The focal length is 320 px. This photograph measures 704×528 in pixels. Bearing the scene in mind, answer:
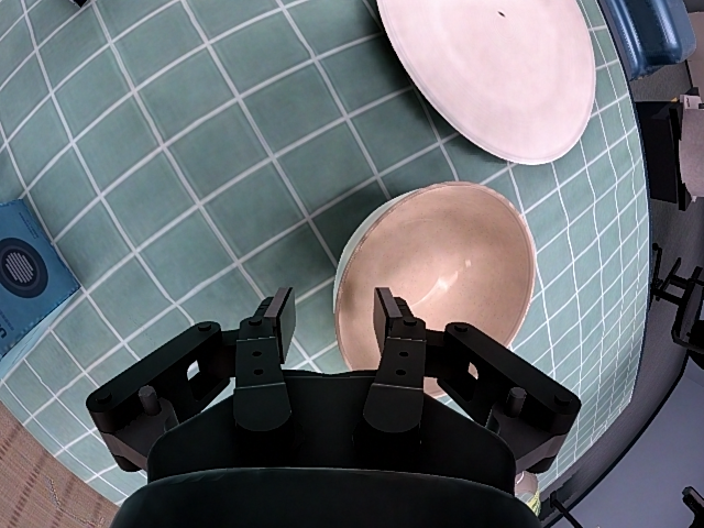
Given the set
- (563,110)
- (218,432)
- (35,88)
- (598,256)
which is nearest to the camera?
(218,432)

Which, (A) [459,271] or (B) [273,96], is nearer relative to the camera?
(B) [273,96]

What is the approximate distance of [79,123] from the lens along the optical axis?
12.3 centimetres

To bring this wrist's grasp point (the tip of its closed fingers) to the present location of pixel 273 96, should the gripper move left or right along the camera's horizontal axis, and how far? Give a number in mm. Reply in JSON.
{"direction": "left", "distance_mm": 33}

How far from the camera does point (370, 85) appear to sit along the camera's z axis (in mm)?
165

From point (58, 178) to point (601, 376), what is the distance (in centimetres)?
61.7

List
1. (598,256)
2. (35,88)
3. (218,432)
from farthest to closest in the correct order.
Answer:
(598,256) → (35,88) → (218,432)

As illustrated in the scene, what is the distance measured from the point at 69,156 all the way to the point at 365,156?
0.577ft

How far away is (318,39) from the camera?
0.149m

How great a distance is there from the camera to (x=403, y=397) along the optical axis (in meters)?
0.064

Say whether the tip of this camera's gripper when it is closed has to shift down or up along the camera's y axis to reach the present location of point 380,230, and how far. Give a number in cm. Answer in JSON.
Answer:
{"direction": "up", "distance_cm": 4.1}

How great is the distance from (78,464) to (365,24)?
0.403 metres

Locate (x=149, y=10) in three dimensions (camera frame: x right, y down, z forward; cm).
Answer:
(-11.5, -14.3, 11.5)

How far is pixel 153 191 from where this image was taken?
0.148 meters

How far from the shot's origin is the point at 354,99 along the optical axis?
0.542 feet

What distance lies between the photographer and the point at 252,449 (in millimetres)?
55

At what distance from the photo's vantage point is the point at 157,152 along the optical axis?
0.470 ft

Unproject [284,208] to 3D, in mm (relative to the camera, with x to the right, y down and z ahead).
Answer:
(-37, -30, 172)

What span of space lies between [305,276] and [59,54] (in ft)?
0.696

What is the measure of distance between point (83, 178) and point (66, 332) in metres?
0.101

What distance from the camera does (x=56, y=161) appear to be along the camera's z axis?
4.86 inches

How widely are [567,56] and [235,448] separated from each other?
316mm

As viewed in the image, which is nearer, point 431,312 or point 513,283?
point 513,283

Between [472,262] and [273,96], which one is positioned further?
[472,262]

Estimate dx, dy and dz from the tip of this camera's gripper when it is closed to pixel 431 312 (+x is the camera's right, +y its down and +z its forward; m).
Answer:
(0.062, 0.010, 0.053)

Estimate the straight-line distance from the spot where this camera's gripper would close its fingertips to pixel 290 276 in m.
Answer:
0.041

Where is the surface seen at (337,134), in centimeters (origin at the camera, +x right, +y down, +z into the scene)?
(-0.8, -7.2, 16.9)
